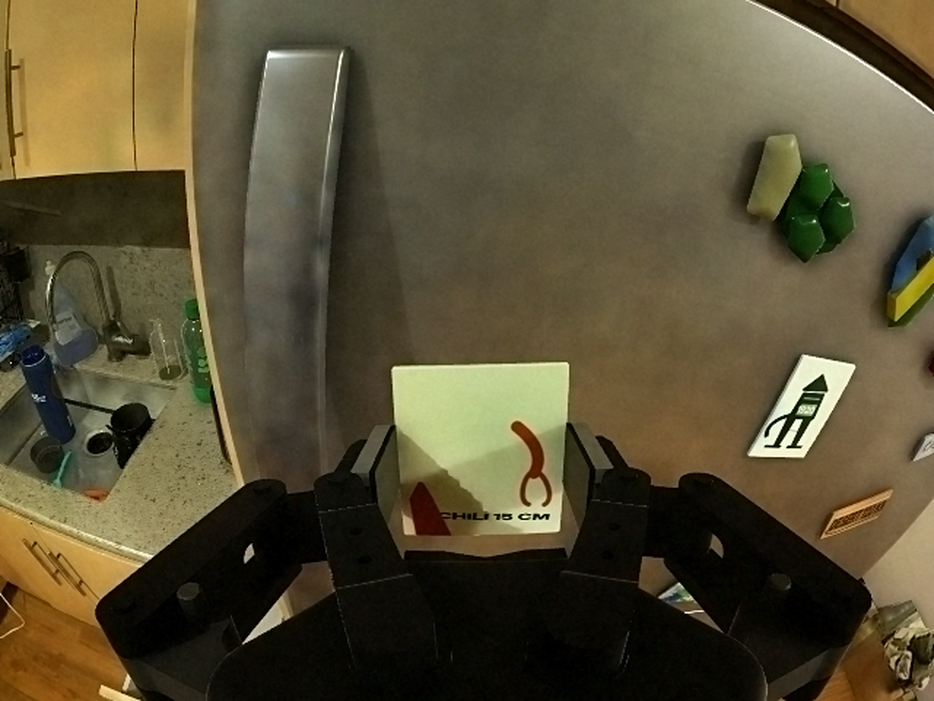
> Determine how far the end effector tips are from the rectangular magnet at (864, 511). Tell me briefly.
The gap from the gripper tips to the rectangular magnet at (864, 511) is around 43.6 centimetres.
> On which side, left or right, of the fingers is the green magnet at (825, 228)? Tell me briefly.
To grasp the green magnet at (825, 228), the jaws have to slide right.
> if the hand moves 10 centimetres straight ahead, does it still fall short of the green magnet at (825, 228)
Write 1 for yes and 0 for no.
0
